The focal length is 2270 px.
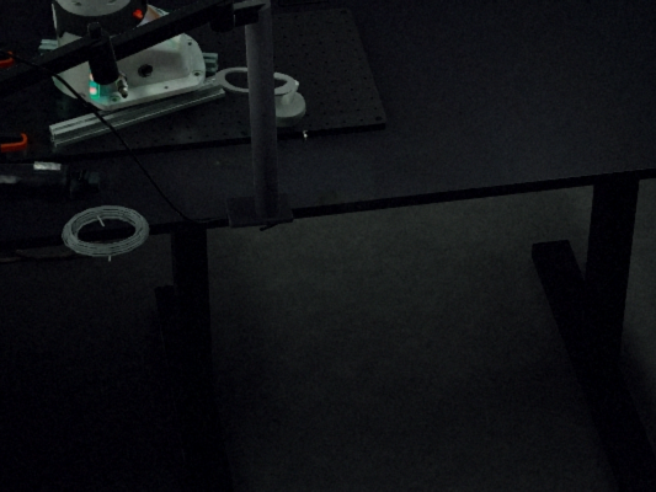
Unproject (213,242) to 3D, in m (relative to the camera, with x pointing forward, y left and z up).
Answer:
(4.263, 0.215, 0.006)

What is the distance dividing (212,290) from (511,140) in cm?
98.8

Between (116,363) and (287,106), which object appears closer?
(287,106)

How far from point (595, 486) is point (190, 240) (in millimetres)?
815

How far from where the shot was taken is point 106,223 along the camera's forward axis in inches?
125.03

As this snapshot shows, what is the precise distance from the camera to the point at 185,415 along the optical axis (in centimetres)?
379.5

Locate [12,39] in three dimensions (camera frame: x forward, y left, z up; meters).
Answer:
(3.489, 0.484, 0.317)

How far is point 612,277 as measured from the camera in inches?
148.15

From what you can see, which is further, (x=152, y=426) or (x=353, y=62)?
(x=152, y=426)

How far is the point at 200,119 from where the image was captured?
333.9 centimetres

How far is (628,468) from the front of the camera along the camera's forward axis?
3747 millimetres

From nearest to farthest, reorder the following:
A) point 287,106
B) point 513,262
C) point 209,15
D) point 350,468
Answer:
point 209,15 → point 287,106 → point 350,468 → point 513,262

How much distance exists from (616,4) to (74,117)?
0.891m

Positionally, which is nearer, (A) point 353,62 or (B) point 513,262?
(A) point 353,62

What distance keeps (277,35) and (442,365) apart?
2.591 feet

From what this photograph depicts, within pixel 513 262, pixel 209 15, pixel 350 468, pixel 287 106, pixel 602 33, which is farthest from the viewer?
pixel 513 262

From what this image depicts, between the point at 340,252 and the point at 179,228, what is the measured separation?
3.552 ft

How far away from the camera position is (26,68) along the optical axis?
2742 millimetres

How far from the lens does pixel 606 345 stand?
3863 millimetres

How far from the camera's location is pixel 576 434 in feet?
12.743

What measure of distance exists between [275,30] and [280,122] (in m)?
0.278

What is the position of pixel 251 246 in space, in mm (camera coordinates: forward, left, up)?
(4256, 143, -1)

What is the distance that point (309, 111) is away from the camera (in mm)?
3358
